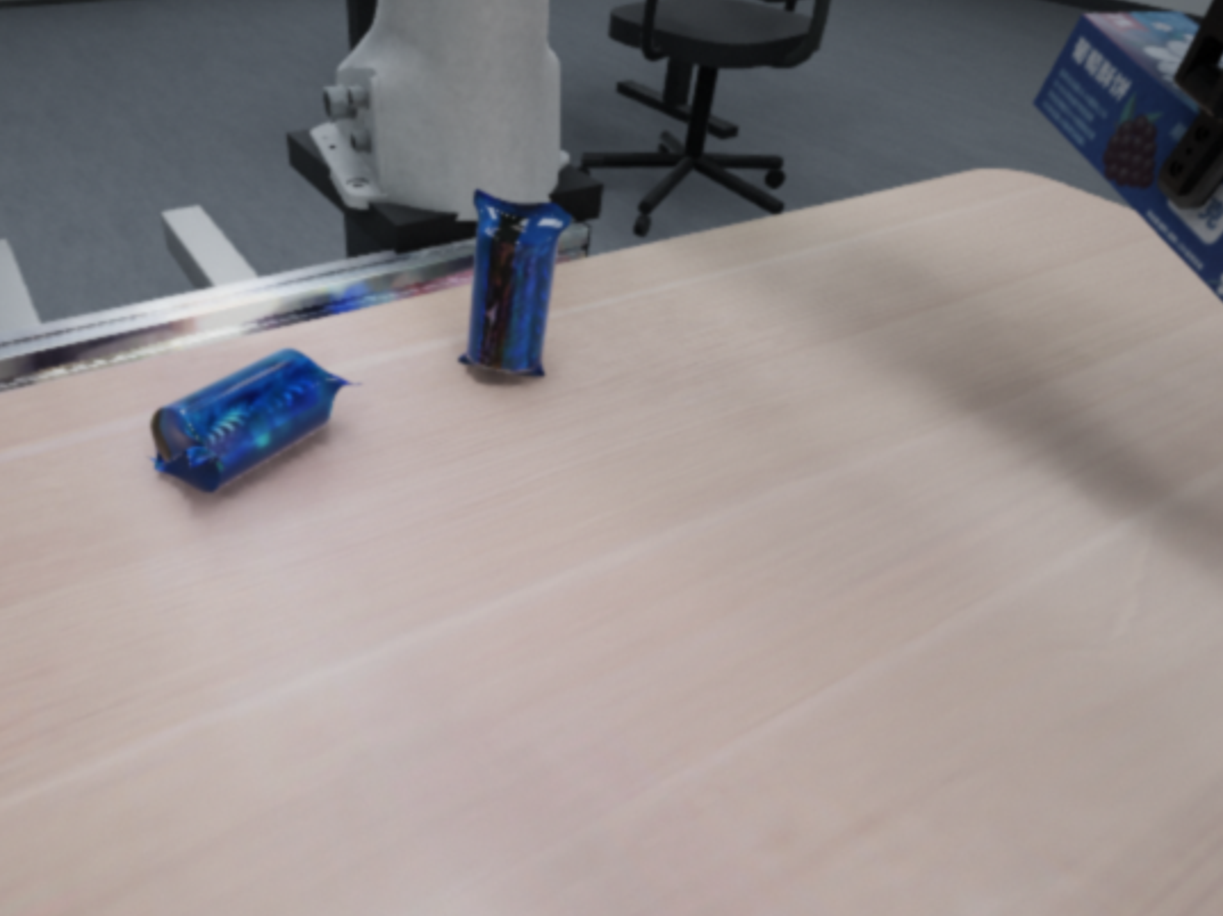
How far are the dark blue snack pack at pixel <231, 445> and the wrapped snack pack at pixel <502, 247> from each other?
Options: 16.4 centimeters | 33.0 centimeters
16.4 centimeters
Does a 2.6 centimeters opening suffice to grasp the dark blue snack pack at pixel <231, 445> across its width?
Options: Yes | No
No
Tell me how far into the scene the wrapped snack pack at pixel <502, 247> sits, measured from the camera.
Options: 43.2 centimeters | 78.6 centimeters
43.2 centimeters
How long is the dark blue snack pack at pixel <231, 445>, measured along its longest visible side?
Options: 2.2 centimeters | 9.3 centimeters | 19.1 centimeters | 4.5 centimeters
9.3 centimeters
